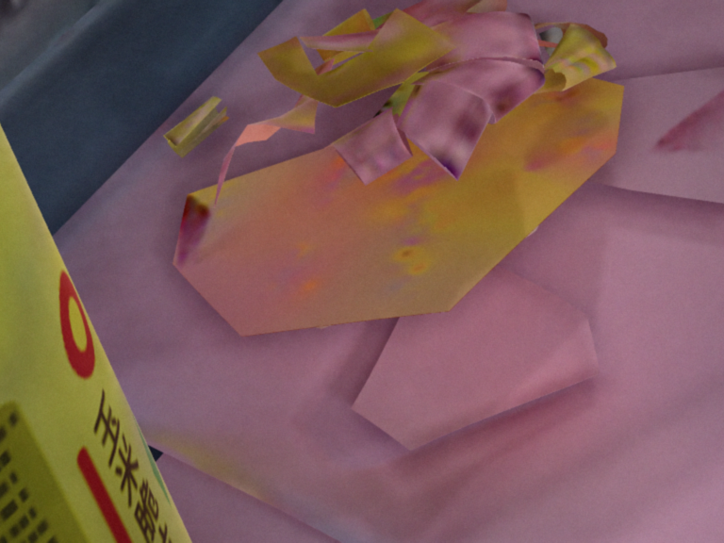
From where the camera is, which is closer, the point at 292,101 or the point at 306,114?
the point at 306,114

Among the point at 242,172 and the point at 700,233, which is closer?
the point at 700,233

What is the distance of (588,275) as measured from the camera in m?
0.467

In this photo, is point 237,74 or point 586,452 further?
point 237,74

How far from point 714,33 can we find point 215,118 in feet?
0.417

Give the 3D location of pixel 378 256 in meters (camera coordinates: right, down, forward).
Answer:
(0.004, -0.003, 0.460)

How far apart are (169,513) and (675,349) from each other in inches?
5.03

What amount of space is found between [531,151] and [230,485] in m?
0.104

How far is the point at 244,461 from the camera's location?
452mm

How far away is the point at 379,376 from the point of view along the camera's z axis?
453 mm

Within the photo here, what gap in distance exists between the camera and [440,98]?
0.447 m

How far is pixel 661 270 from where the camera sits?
463 mm

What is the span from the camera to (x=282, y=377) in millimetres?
467

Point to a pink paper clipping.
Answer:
(483, 363)

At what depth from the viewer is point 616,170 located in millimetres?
481

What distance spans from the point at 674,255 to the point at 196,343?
0.113m

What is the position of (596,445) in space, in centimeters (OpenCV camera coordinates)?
(4.9, 3.7, 43.3)

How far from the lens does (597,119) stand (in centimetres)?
47.4
